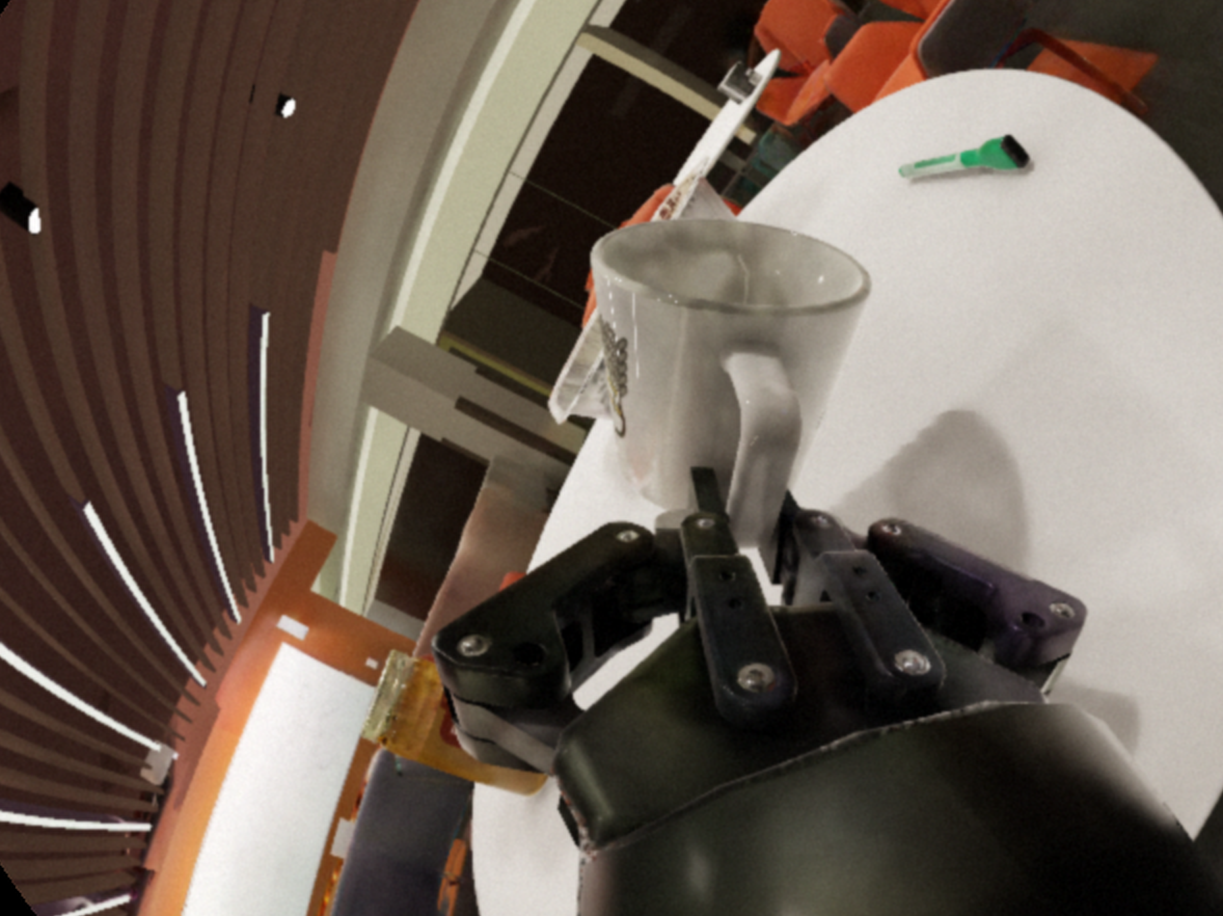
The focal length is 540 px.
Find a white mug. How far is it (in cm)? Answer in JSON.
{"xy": [697, 342], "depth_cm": 14.3}
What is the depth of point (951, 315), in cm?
22.9
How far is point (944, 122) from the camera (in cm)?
30.2
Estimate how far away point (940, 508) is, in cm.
18.8
